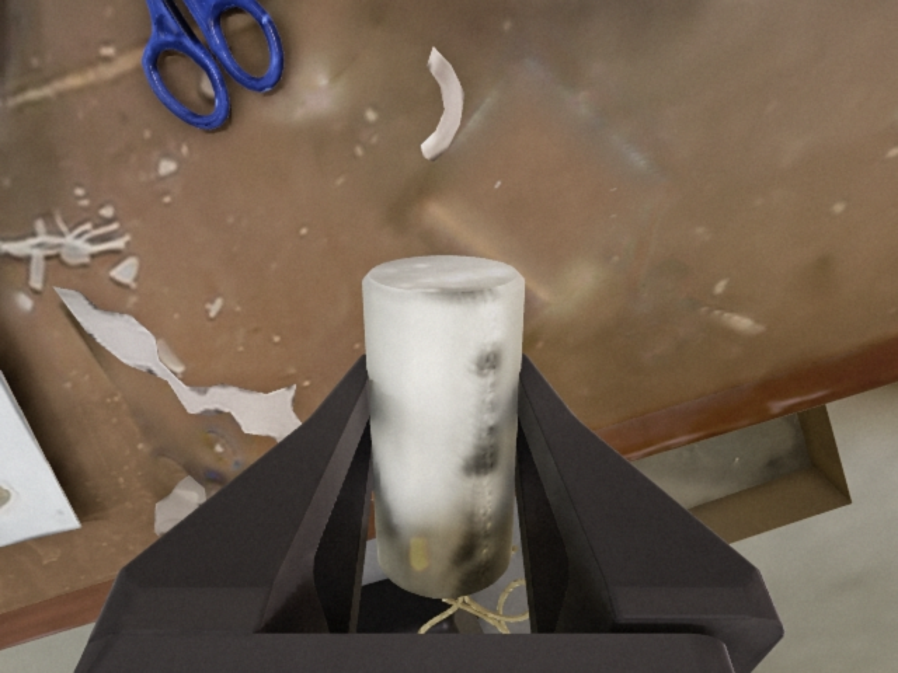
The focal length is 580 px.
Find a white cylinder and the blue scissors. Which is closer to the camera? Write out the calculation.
White cylinder: pixel (444, 352), depth ≈ 11.0 cm
Blue scissors: pixel (167, 18), depth ≈ 20.5 cm
Depths: 11.0 < 20.5
Answer: white cylinder
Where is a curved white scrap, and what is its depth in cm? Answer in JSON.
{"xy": [451, 105], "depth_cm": 21.8}
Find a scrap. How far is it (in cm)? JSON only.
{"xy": [263, 419], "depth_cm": 26.6}
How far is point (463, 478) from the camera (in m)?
0.12
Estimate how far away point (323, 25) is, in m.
0.21
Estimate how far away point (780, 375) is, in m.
0.26
